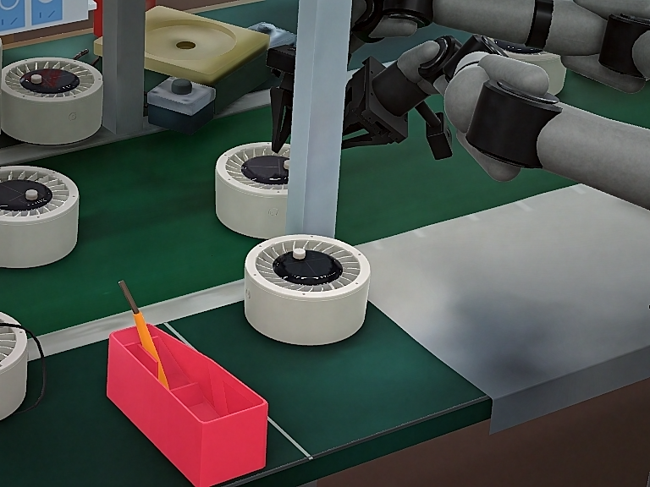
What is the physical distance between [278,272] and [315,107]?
0.19 m

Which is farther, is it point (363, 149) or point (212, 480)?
point (363, 149)

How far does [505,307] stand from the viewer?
87.84 inches

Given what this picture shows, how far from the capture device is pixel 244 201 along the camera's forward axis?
2324 mm

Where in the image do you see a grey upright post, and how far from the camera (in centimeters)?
[317, 122], 216.1 centimeters

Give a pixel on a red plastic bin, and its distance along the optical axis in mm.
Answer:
[219, 413], 1994 mm

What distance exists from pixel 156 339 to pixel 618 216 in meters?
0.73

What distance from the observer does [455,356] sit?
213.1 cm

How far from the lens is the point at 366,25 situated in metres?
2.33

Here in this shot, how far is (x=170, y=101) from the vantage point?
256.4 centimetres

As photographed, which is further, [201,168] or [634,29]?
[201,168]

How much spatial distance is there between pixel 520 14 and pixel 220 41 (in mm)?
566

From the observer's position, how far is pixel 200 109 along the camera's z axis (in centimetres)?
257.7

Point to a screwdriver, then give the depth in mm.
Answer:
[142, 328], 1971 mm

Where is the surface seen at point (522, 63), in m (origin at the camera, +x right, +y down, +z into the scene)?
(0.192, -0.175, 1.851)

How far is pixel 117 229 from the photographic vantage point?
234.8 cm

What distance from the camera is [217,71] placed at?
2621mm

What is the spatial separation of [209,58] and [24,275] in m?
0.55

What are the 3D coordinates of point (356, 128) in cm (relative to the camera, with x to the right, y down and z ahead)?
(3.8, -13.9, 230.3)

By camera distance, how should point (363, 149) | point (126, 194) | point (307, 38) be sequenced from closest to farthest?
point (307, 38) < point (126, 194) < point (363, 149)
